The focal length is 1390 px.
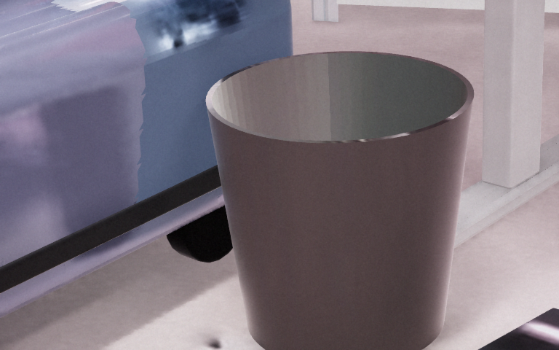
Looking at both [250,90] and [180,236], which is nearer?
[250,90]

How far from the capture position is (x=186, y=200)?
1.675 m

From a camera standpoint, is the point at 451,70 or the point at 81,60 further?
the point at 451,70

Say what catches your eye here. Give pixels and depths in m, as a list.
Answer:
- bin [308, 177]: 1.474 m

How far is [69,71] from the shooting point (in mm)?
1496

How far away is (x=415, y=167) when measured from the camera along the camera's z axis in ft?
4.874

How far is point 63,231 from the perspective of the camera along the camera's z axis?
1535 mm

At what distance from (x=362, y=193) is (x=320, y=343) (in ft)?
0.662

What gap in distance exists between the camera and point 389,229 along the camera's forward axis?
1.509 meters

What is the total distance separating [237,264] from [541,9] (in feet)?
1.942

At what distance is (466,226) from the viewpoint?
6.117 ft

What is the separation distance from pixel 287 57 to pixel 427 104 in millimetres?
182

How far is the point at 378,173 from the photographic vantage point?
147.0cm

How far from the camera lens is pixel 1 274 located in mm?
1476

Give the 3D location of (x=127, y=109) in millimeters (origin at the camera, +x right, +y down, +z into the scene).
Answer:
(-172, -73, 1566)

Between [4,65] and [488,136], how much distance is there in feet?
2.520

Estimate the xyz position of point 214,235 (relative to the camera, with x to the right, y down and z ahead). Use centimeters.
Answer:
(-8.6, 7.9, 183.4)

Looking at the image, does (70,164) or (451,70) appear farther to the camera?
(451,70)
